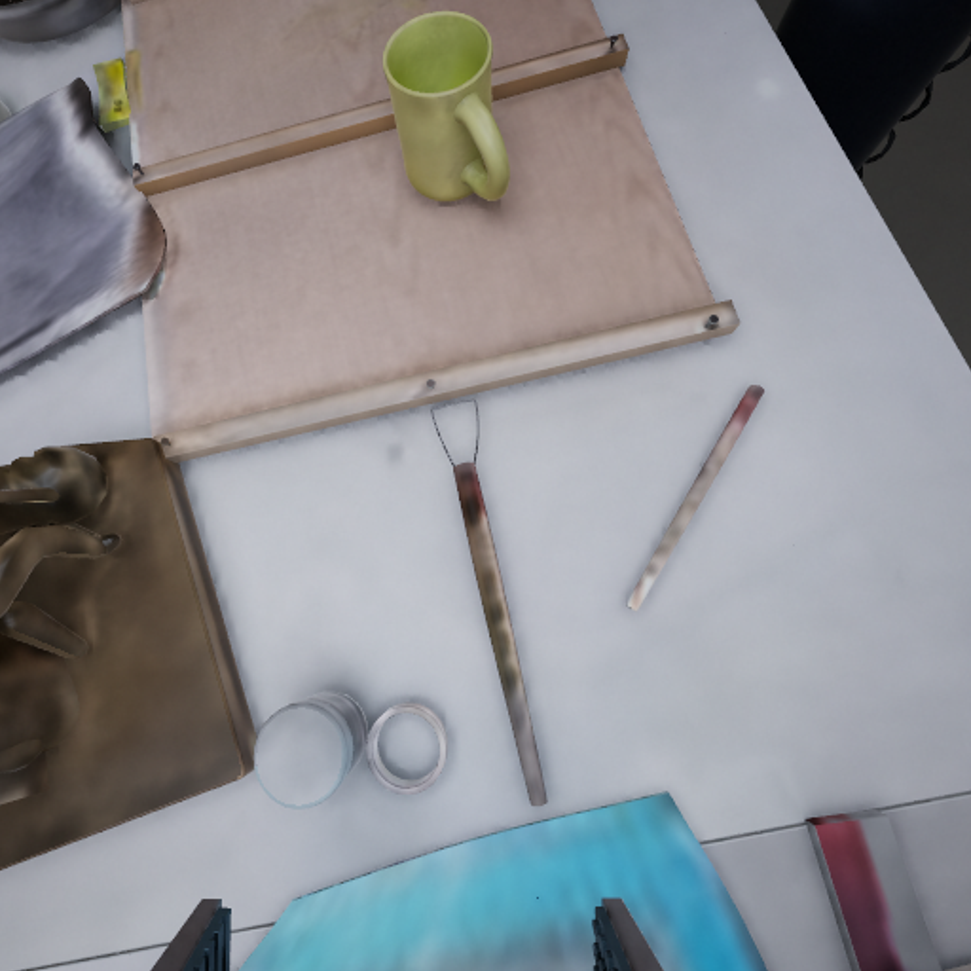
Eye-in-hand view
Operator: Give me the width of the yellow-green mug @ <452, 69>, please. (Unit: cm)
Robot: 7.2 centimeters
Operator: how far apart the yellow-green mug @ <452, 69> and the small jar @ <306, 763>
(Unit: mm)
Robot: 513 millimeters
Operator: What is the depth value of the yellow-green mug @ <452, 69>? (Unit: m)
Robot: 0.389 meters
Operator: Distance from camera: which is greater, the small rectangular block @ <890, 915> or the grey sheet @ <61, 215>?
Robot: the grey sheet
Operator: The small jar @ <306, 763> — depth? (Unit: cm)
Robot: 28.8 centimeters
